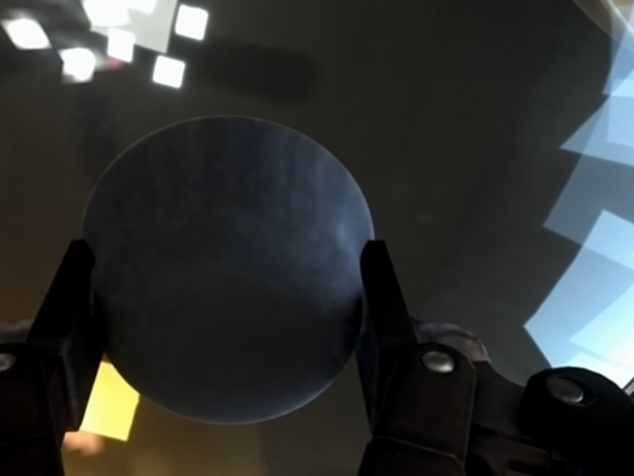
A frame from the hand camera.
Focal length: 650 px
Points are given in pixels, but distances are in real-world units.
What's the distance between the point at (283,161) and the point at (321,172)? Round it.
About 1 centimetre
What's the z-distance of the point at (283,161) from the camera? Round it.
About 13 centimetres
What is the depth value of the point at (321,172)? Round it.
About 13 centimetres
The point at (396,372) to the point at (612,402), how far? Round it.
About 3 centimetres
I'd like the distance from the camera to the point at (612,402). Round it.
About 10 centimetres
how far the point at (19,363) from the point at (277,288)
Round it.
About 4 centimetres
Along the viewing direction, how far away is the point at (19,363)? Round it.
About 10 centimetres
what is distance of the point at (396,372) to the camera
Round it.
About 10 centimetres
